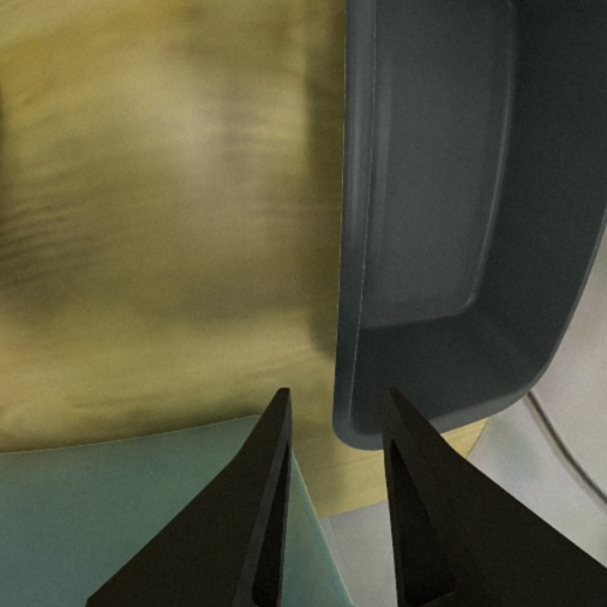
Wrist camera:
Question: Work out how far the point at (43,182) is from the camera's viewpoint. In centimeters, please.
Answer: 10.3 cm

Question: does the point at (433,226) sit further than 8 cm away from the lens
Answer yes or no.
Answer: yes

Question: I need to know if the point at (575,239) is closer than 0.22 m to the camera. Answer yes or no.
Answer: yes

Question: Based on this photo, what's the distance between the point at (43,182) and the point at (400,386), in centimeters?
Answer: 18.7 cm

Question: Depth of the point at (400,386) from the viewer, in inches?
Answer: 6.0 in

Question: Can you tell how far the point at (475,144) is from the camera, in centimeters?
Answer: 13.3 cm

